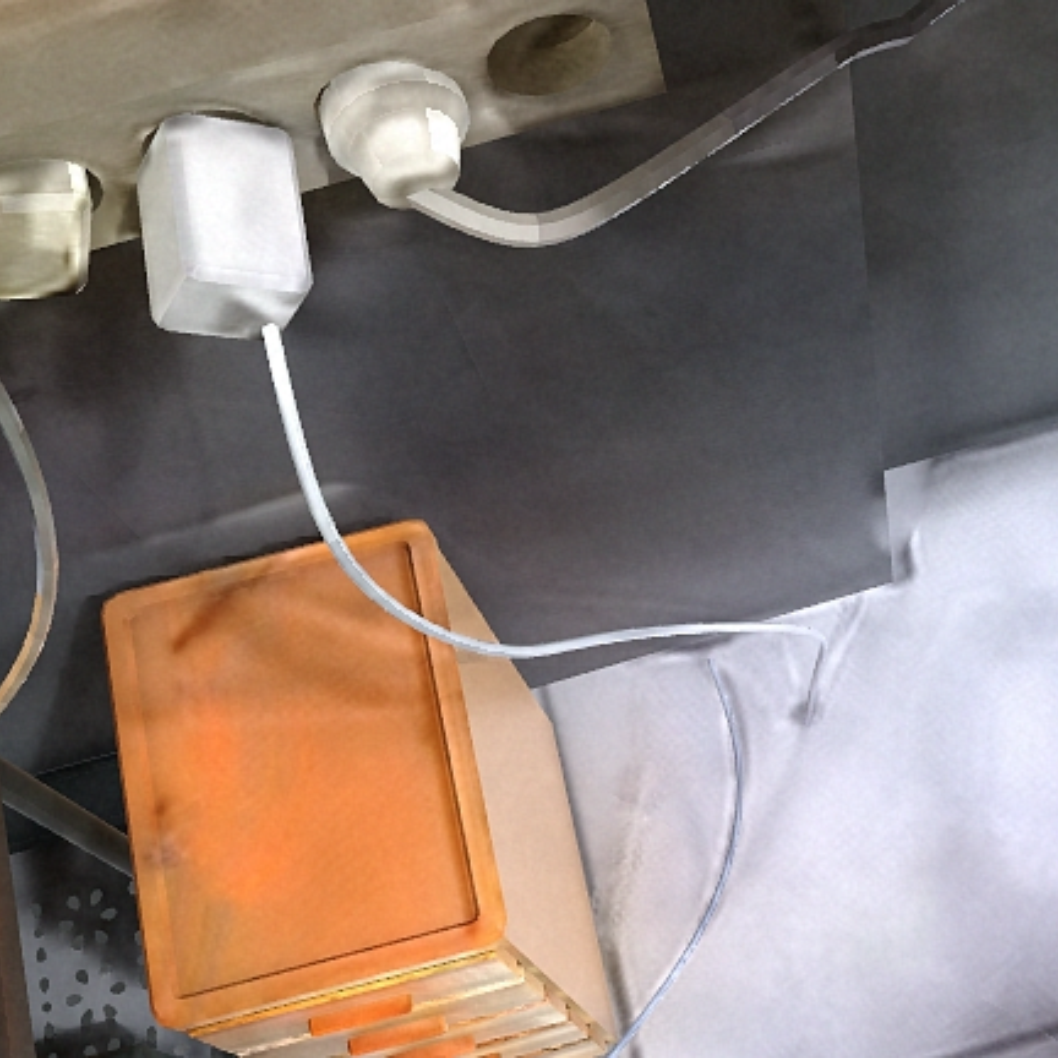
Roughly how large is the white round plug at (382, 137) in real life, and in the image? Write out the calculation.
Real size ≈ 3.6 cm
Edge pixels: (331, 154), (467, 109)
Size in pixels = sqrt((467 - 331)^2 + (154 - 109)^2) = 143 px
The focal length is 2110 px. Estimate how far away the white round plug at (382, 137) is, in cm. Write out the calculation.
Depth = focal length * real size / size in pixels = 2110 * 3.6 / 143 = 53.1 cm
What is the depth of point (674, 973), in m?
1.044
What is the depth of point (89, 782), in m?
1.018
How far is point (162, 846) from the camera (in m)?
0.793
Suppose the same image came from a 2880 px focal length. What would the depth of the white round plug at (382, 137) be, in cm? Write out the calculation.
Depth = focal length * real size / size in pixels = 2880 * 3.6 / 143 = 72.5 cm
